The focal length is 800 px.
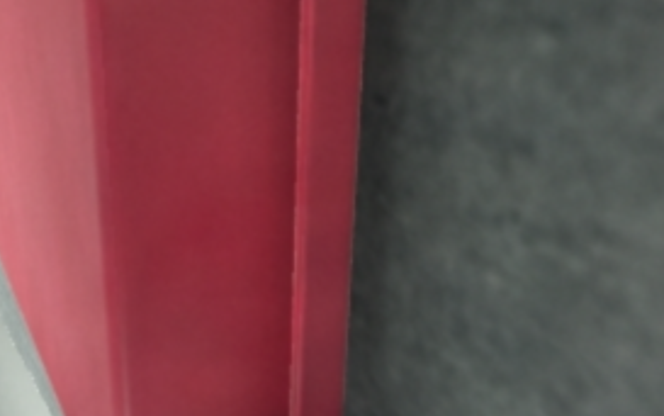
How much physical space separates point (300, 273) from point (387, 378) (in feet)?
0.15

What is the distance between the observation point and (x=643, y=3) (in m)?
0.09

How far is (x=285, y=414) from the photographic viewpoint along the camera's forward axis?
132 millimetres

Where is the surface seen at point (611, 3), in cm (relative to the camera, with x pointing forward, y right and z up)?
(9.4, 3.2, 2.3)

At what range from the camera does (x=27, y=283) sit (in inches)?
7.75

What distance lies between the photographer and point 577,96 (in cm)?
10.0

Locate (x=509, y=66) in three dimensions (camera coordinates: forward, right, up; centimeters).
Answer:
(10.9, 2.3, 1.9)

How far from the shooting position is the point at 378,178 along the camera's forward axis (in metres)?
0.14

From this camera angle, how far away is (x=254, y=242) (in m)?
0.12

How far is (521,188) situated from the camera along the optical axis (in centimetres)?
11.1

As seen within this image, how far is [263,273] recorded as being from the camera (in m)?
0.12

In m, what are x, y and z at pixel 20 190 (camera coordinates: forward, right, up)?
(0.184, -0.074, 0.004)

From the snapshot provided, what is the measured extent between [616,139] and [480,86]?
0.074 feet

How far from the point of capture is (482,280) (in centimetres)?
12.0
